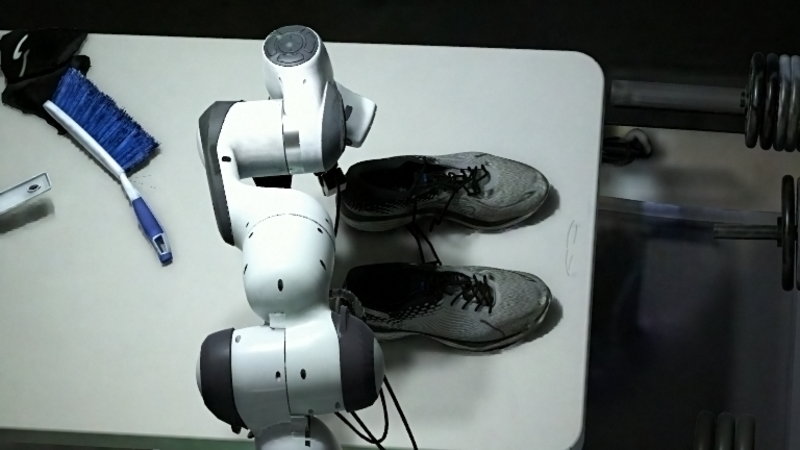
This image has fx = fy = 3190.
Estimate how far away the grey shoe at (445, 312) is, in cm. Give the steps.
True size ≈ 11.1 cm
Edges: (444, 344), (448, 265)
Apparent size = √((448 − 444)² + (344 − 265)²) = 79 px
Distance from the camera = focal length × true size ÷ apparent size = 3190 × 11.1 ÷ 79 = 448.2 cm
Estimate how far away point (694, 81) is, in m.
5.423
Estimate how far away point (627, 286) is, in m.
5.009
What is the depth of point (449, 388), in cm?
431.0
